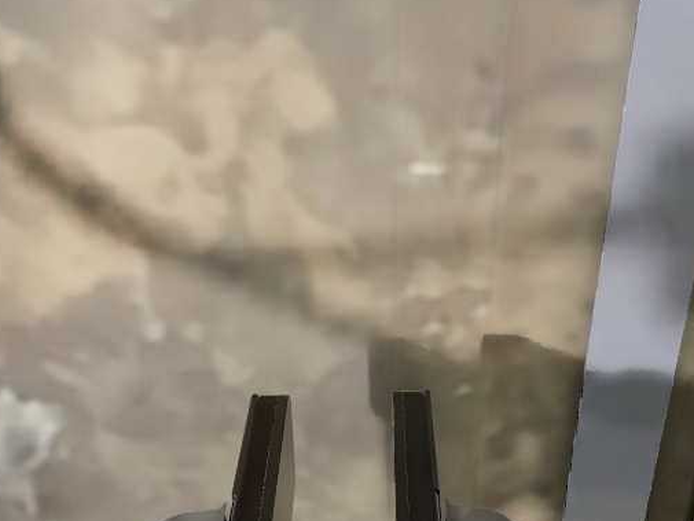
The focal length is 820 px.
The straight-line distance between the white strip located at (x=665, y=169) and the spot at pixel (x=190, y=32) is 94 mm.
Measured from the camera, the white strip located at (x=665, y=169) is 155 mm away.
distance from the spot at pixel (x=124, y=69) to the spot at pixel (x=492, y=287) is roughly 85 mm
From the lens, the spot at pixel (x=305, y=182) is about 162 mm away.
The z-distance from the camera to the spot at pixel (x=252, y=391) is 186 mm.
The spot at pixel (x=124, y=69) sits 152 mm from the camera.
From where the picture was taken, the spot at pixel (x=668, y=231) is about 161 mm away.
